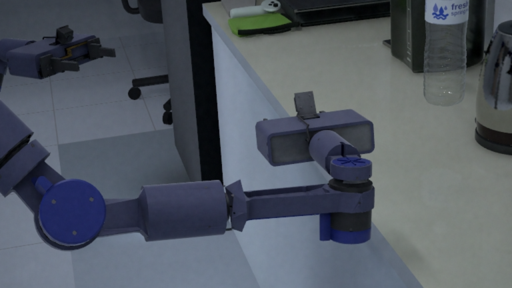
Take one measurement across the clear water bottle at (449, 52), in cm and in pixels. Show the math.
Actual size ≈ 8.7 cm
Endpoints: (424, 52), (466, 53)
Apparent size = sqrt((466 - 424)^2 + (53 - 52)^2) = 42 px
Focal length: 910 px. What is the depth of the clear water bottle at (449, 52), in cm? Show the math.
Distance from the camera = focal length * actual size / apparent size = 910 * 8.7 / 42 = 188.5 cm
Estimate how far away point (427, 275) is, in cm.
134.2
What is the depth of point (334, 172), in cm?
110.3
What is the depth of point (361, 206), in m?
1.098
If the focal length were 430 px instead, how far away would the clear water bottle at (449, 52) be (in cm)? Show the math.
Distance from the camera = focal length * actual size / apparent size = 430 * 8.7 / 42 = 89.1 cm
